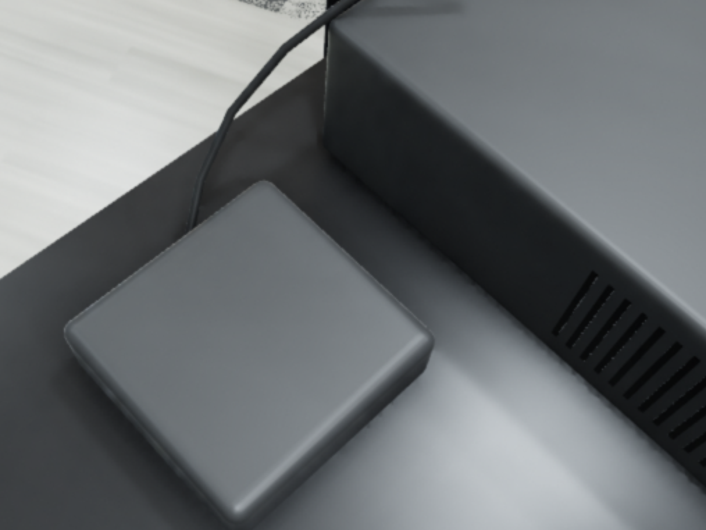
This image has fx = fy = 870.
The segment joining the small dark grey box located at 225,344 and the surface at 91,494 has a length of 9 centimeters.
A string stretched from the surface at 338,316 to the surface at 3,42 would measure 140 centimeters.
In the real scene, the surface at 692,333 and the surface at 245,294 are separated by 18 centimeters, point to point.
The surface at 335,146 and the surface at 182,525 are 19 centimeters apart.
